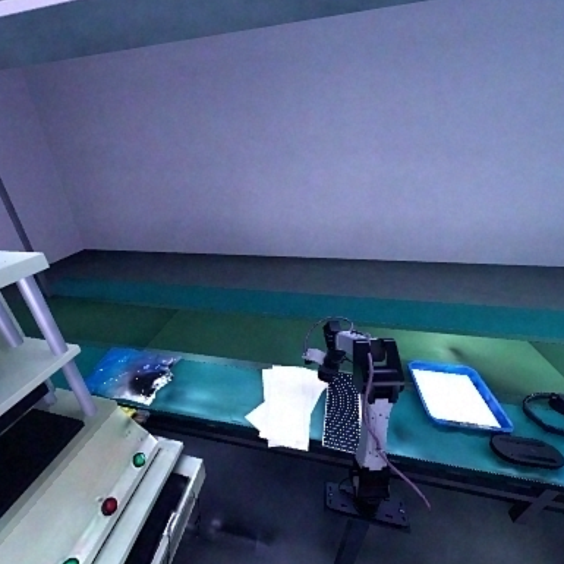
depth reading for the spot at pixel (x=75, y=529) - 0.58 meters
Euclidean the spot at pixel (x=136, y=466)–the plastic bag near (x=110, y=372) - 0.43 meters
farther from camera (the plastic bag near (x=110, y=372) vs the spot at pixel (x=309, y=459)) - the spot at pixel (x=309, y=459)
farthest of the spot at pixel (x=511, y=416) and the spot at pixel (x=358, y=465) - the spot at pixel (x=511, y=416)
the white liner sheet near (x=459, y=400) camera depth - 1.08 meters
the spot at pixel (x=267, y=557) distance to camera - 1.06 meters
